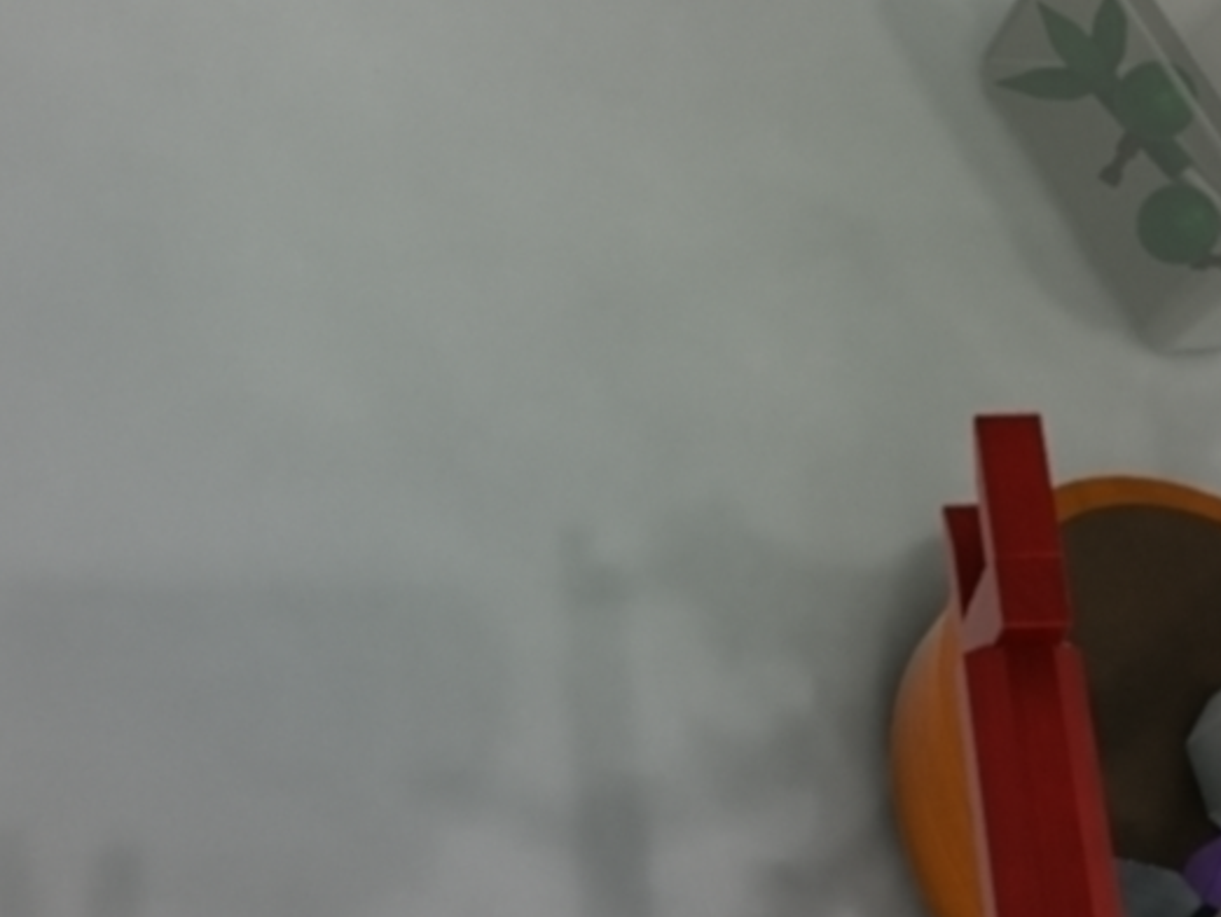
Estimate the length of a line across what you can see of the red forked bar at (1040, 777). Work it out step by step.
True size ~ 1.3 cm
Edges: (968, 786), (1099, 770)
Size in pixels = sqrt((1099 - 968)**2 + (786 - 770)**2) = 132 px
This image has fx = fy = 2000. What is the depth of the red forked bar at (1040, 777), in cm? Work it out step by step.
Distance = focal length * true size / size in pixels = 2000 * 1.3 / 132 = 19.7 cm
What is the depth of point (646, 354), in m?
0.436
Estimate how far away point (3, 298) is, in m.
0.372
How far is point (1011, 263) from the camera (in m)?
0.515
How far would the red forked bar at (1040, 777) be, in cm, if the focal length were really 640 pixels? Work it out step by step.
Distance = focal length * true size / size in pixels = 640 * 1.3 / 132 = 6.3 cm
